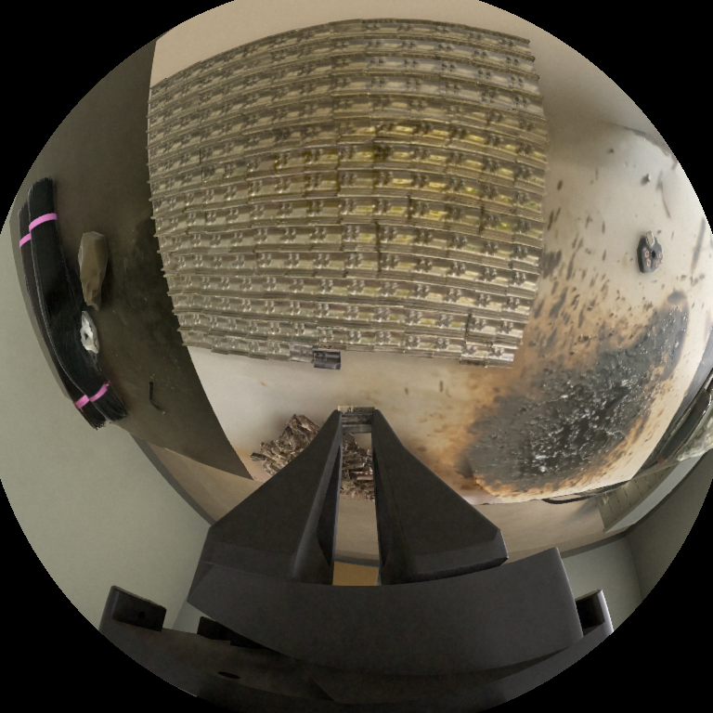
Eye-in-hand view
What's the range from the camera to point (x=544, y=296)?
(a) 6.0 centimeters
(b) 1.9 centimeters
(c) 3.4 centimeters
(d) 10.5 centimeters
(d)

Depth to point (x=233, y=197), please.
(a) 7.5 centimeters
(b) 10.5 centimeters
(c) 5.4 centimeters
(b)

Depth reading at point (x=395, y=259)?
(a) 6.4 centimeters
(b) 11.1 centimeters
(b)

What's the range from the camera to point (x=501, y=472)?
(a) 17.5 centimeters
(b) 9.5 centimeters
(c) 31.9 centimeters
(a)

